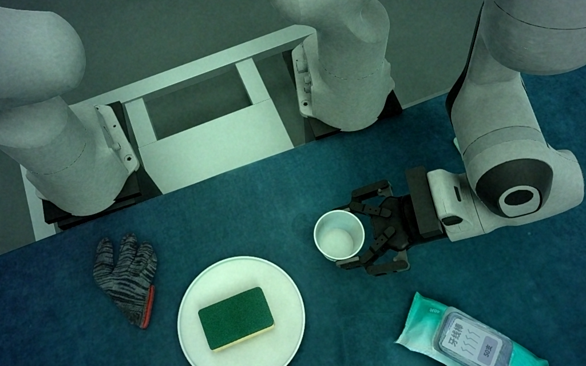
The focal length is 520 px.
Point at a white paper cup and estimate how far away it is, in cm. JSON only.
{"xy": [341, 235], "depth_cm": 83.2}
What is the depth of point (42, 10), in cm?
206.7
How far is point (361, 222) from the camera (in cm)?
88.3
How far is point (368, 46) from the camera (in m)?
0.755
